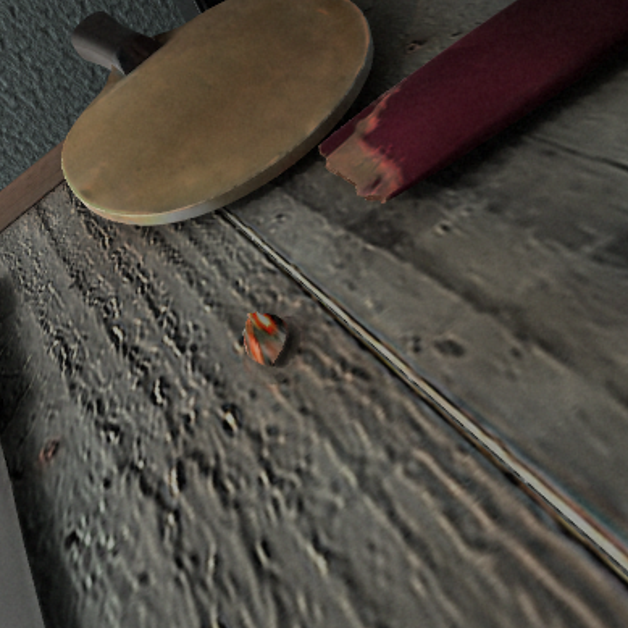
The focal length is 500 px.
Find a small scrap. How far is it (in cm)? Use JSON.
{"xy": [267, 338], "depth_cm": 14.1}
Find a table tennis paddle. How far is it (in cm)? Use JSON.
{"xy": [249, 112], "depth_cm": 20.8}
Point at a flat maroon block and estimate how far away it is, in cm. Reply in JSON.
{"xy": [438, 136], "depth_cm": 14.8}
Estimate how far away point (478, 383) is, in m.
0.115
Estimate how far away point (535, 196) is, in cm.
13.6
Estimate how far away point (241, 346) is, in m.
0.152
